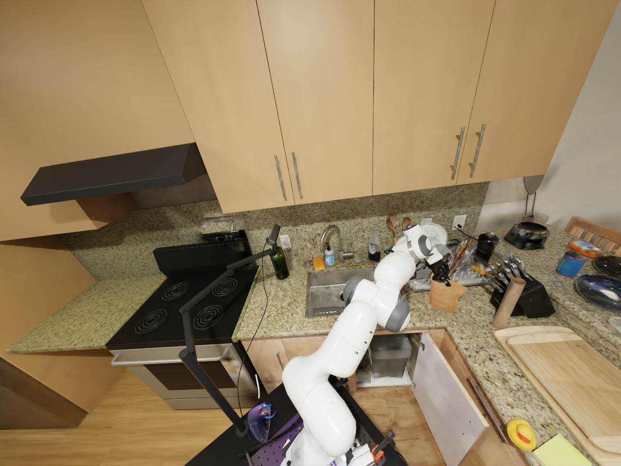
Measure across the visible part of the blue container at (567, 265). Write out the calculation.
True span ~ 13.2 cm
Edge pixels: (564, 276), (578, 252)
Apparent span = sqrt((578 - 564)**2 + (276 - 252)**2) = 28 px
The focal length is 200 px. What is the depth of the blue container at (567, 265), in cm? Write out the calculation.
Depth = focal length * true span / apparent span = 200 * 13.2 / 28 = 94.3 cm
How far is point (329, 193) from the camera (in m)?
1.012
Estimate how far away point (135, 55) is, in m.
0.764
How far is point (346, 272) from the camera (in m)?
1.482
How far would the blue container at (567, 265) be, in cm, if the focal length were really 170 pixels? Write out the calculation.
Depth = focal length * true span / apparent span = 170 * 13.2 / 28 = 80.1 cm
